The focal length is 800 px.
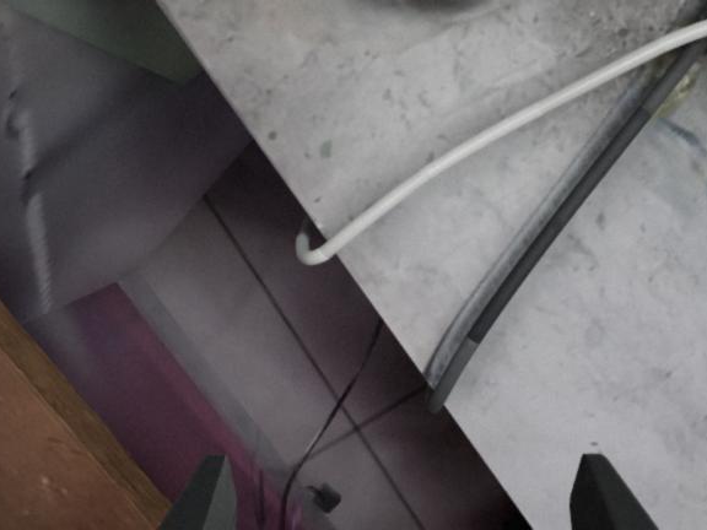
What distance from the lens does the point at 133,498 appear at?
25.9cm

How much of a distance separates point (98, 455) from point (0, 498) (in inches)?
1.24

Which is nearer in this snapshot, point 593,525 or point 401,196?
point 593,525

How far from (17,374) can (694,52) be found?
21.2 cm

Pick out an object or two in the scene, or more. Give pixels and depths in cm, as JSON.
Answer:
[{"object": "white power cord", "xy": [571, 93], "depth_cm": 19.0}, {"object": "dark grey cord", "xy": [630, 129], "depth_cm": 19.6}]

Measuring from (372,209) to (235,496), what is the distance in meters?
0.090

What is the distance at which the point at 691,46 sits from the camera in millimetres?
191

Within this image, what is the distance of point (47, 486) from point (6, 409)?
0.089 feet

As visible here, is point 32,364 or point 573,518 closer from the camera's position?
point 573,518

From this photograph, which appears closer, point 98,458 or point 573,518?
point 573,518

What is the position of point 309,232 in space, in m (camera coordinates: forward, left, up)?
(0.240, 0.013, 0.010)

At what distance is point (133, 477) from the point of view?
268 millimetres

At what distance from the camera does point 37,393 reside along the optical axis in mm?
252

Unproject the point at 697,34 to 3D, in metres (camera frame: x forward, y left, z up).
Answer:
(0.182, -0.079, 0.053)

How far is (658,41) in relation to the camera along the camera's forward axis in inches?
7.27

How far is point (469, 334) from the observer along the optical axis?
205mm

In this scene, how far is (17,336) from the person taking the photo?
0.870ft

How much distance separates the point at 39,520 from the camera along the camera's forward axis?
0.255m
